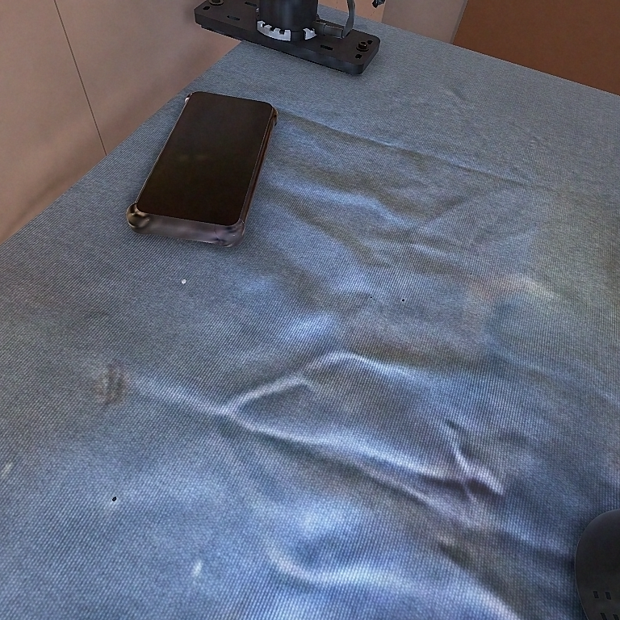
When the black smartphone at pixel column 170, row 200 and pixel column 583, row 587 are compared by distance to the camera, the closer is pixel column 583, row 587.
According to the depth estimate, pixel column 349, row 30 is 0.434 meters from the camera.
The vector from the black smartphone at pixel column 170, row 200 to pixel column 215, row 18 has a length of 0.281 meters.
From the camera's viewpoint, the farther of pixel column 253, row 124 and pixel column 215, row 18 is pixel column 215, row 18.
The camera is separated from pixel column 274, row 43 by 0.447 meters.
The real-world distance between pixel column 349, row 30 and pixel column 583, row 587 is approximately 0.488 meters.
